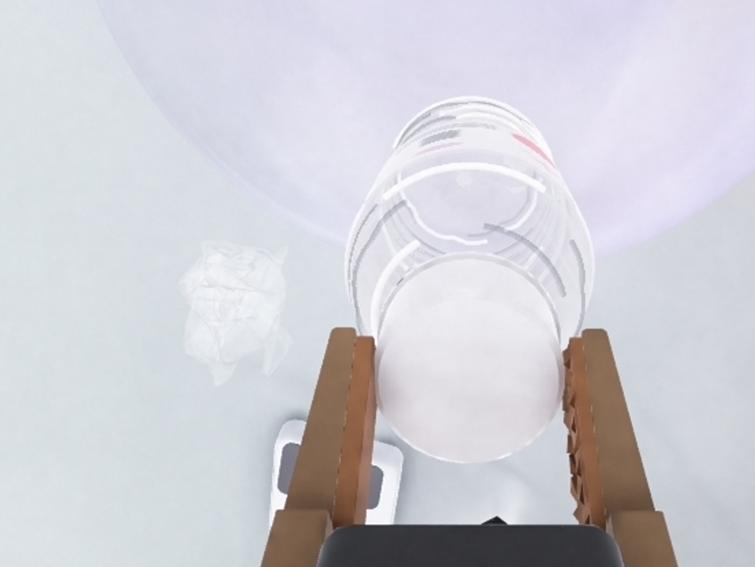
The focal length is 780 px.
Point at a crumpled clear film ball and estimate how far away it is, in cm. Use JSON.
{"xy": [231, 281], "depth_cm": 40.6}
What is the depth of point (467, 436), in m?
0.14
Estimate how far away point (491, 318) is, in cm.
12.8
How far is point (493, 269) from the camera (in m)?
0.14
